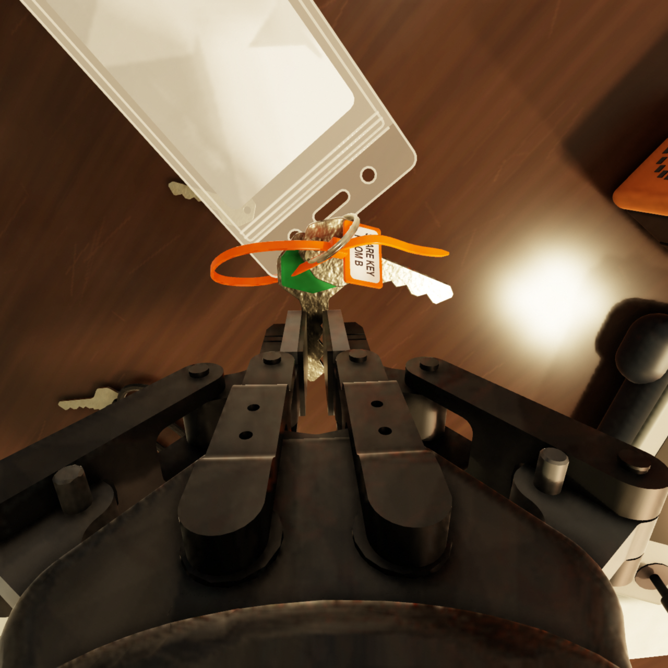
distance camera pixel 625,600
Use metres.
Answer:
About 0.321 m.
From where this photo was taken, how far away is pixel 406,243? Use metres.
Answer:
About 0.136 m.
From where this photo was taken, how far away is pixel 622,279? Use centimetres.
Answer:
About 26.6 cm.
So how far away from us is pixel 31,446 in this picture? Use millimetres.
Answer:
About 84 mm.
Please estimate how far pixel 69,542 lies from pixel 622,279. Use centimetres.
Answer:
About 30.2 cm.
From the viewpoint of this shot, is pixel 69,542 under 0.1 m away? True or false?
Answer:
True.
